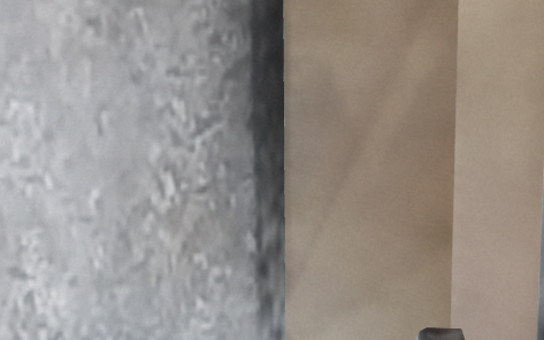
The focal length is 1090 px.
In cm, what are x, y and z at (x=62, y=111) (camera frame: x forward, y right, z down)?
(89.8, -16.8, -4.6)

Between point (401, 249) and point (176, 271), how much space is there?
12.19 inches

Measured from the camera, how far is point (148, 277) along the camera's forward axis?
3.099ft

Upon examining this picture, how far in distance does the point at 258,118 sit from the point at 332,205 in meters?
0.202

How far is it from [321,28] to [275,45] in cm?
18.2

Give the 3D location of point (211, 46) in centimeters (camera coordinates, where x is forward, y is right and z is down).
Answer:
(94.0, -5.1, -10.4)

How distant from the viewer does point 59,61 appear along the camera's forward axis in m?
0.892

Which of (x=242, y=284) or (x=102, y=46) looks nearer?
(x=102, y=46)

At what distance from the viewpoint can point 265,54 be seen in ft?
3.149

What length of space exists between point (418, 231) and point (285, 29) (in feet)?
0.769

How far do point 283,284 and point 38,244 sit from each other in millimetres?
225

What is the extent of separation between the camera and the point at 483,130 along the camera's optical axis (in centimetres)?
22.3

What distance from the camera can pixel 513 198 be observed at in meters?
0.215

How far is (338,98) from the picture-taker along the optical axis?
2.511 feet

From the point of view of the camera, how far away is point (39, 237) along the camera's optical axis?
0.903 m

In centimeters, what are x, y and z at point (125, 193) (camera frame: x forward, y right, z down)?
(92.7, -12.2, 2.0)

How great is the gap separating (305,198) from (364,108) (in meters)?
0.120

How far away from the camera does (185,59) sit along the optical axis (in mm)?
933

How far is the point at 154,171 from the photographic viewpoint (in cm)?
93.4
